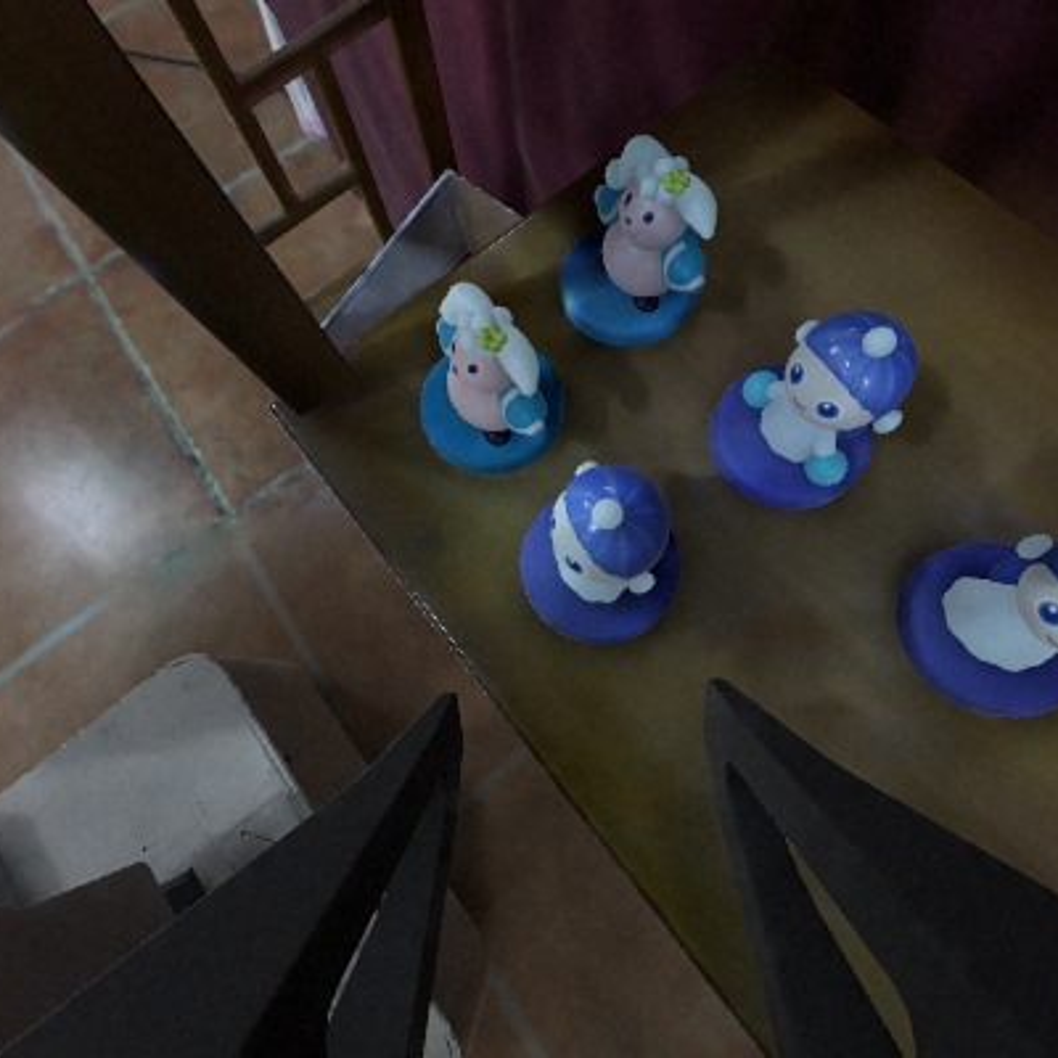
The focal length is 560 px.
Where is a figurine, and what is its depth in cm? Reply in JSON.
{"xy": [654, 228], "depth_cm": 15.1}
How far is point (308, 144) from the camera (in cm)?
109.2
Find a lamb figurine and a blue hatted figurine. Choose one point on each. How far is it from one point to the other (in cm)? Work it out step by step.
Lamb figurine: at (514, 400), depth ≈ 14.8 cm
Blue hatted figurine: at (580, 583), depth ≈ 14.7 cm
Gap in the image plane ≈ 5.1 cm
Depth gap = 14.8 - 14.7 = 0.1 cm
Straight-line distance = sqrt(gap in the image plane^2 + depth gap^2) = sqrt(5.1^2 + 0.1^2) = 5.1 cm
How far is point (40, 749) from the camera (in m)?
0.829
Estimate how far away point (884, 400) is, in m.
0.124
